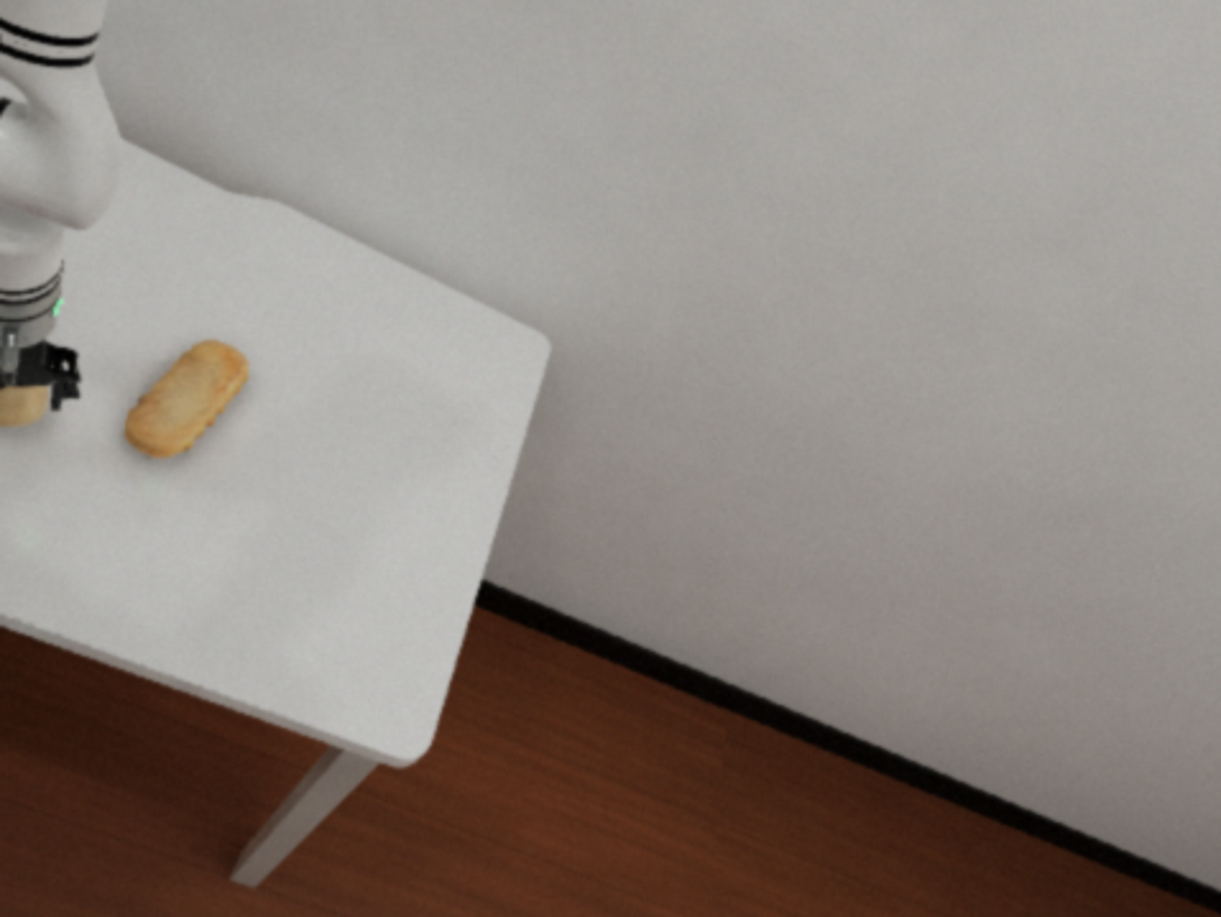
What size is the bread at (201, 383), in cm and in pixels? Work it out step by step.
Actual span ≈ 15.2 cm
Endpoints: (138, 451), (237, 347)
Span in the image = √((237 − 138)² + (451 − 347)²) = 144 px
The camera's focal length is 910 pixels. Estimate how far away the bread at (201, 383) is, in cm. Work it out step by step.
Distance = focal length × actual span / span in the image = 910 × 15.2 / 144 = 96.1 cm
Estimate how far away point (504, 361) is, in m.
1.188
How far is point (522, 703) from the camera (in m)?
1.725
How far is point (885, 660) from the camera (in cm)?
172.6
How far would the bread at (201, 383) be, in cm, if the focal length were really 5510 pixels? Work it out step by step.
Distance = focal length × actual span / span in the image = 5510 × 15.2 / 144 = 581.6 cm
